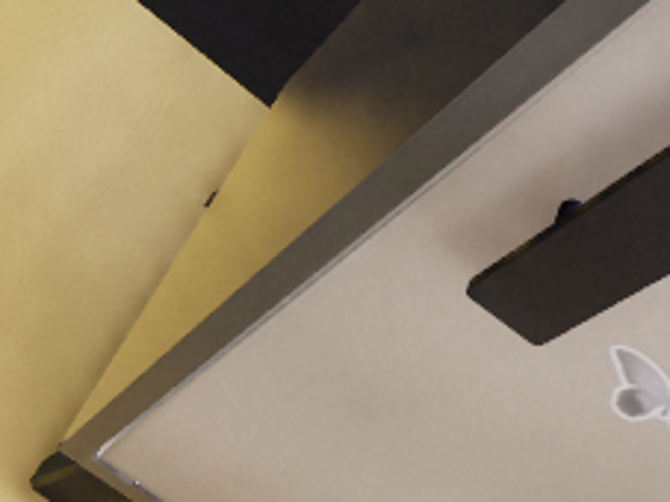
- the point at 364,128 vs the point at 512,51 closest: the point at 512,51
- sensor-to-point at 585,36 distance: 32.4 centimeters
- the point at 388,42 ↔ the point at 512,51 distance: 21.0 centimeters
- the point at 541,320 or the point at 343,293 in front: the point at 541,320
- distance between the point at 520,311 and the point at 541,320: 0.7 centimeters
